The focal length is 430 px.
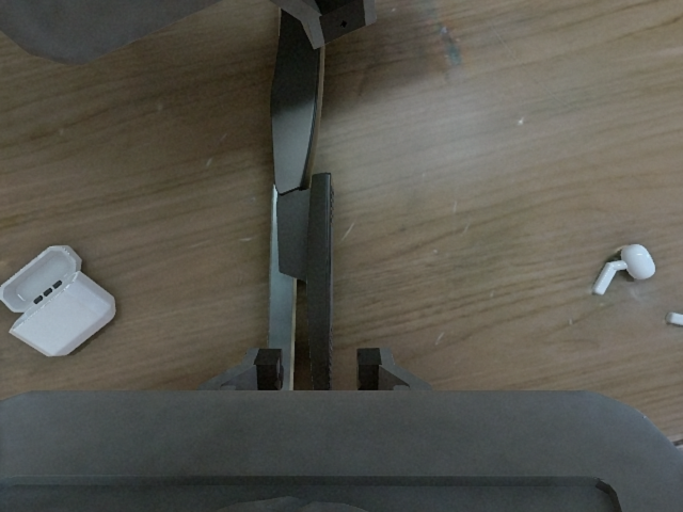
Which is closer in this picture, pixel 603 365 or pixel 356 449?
pixel 356 449

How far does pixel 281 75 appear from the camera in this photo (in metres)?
0.232

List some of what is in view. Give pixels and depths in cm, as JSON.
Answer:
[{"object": "white earbud case", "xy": [81, 306], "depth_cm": 24.7}]

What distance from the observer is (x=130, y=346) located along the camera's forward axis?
272 mm

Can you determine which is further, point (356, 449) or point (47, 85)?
point (47, 85)

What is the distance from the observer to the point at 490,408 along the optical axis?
0.417 ft

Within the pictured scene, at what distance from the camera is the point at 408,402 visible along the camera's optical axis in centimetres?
12.9

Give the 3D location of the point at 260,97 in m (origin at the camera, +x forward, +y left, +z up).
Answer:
(0.266, 0.050, 0.099)

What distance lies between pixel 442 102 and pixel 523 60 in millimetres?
56

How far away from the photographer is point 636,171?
26.6cm

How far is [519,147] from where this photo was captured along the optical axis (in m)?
0.266

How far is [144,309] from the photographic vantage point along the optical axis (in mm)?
271

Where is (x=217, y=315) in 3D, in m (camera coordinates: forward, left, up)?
(0.271, 0.079, -0.038)

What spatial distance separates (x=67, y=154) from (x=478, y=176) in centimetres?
25.8

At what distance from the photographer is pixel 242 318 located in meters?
0.271

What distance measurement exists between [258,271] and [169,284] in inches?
2.26

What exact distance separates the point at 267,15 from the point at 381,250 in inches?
6.36
